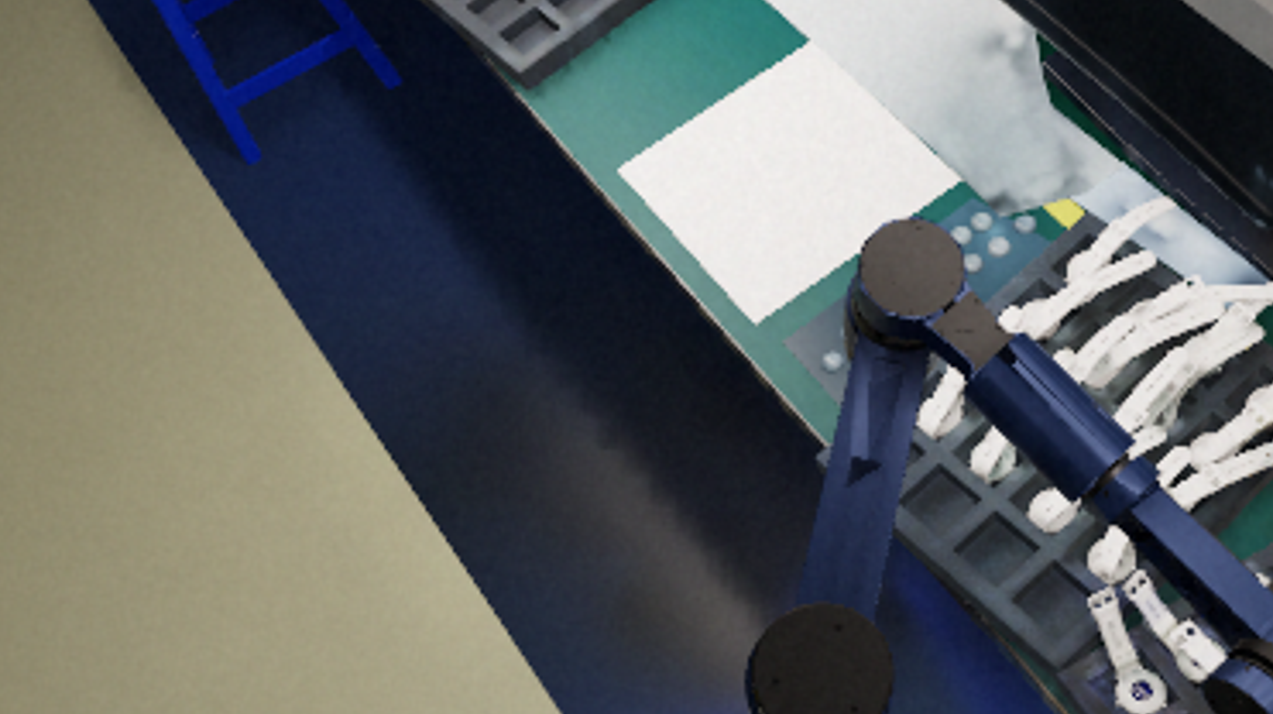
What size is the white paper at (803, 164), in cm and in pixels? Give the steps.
Actual size ≈ 29.4 cm
Edges: (686, 246), (885, 108)
Apparent size = √((885 - 686)² + (246 - 108)²) = 242 px
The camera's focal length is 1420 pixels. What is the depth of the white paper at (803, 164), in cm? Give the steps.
Depth = focal length · actual size / apparent size = 1420 · 29.4 / 242 = 172.5 cm
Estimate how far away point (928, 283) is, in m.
0.947
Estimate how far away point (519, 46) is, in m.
1.834
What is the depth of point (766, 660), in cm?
83.4
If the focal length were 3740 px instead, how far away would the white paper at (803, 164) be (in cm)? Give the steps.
Depth = focal length · actual size / apparent size = 3740 · 29.4 / 242 = 454.4 cm
